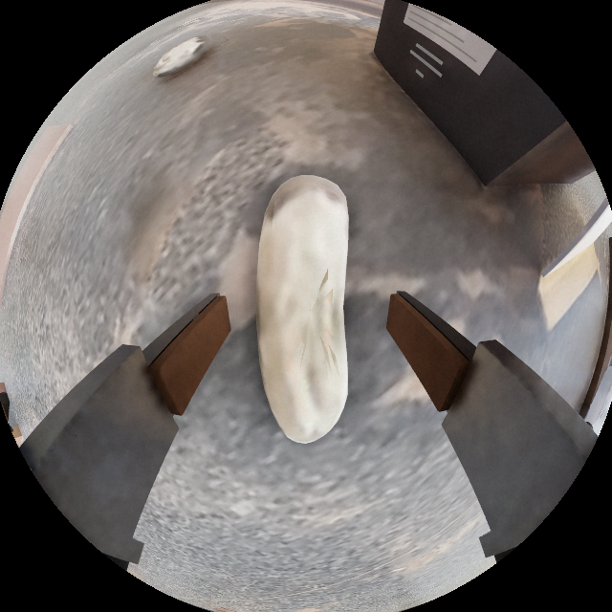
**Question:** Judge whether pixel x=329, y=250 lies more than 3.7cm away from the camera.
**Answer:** Yes.

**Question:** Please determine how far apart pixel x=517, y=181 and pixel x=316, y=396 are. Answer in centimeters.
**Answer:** Approximately 21.1cm.

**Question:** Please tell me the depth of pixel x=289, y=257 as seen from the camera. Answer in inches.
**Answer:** Approximately 3.0in.

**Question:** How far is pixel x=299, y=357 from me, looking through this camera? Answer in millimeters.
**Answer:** Approximately 76mm.

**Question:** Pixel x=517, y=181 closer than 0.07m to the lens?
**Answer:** No.

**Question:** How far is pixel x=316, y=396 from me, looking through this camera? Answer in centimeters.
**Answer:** Approximately 7.5cm.

